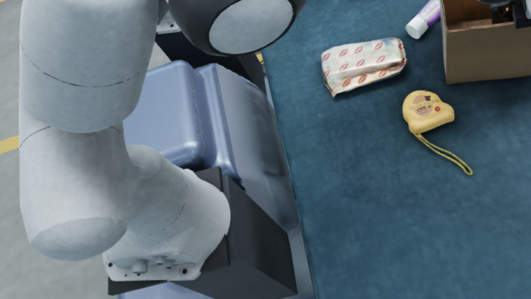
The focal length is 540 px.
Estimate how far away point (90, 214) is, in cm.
53.9
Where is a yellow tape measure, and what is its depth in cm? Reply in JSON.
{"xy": [419, 106], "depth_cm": 90.4}
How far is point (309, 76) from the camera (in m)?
1.011
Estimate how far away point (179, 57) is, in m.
1.228
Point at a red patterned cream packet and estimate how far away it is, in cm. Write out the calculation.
Pixel: (367, 64)
Opposite edges: (322, 75), (403, 47)
Apparent span = √((403 − 322)² + (75 − 47)²) = 86 px
True span ≈ 15.5 cm
Distance from the camera = focal length × true span / apparent span = 540 × 15.5 / 86 = 97.3 cm
